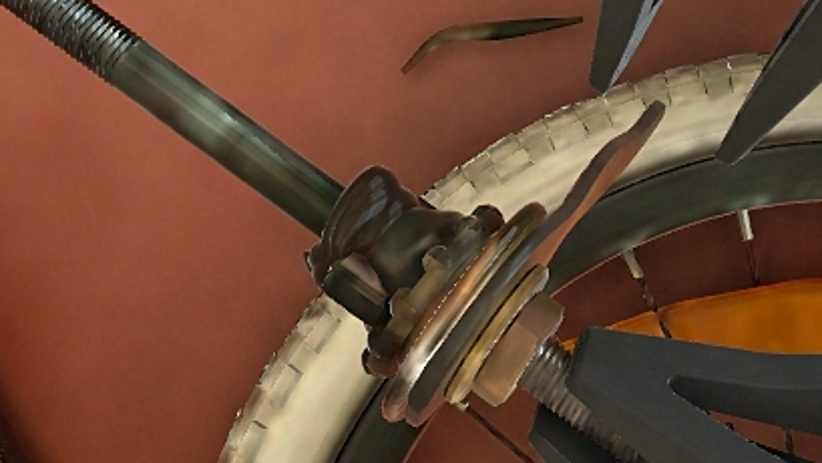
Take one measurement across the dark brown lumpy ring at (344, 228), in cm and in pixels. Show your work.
Actual size ≈ 2.1 cm
Endpoints: (303, 264), (399, 181)
Apparent size = √((399 − 303)² + (264 − 181)²) = 127 px
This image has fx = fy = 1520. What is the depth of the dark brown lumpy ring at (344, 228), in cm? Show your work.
Depth = focal length × actual size / apparent size = 1520 × 2.1 / 127 = 25.1 cm
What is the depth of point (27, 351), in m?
0.476
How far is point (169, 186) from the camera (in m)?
0.482
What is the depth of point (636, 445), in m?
0.227
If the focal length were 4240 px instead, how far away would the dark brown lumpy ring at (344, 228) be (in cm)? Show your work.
Depth = focal length × actual size / apparent size = 4240 × 2.1 / 127 = 70.1 cm
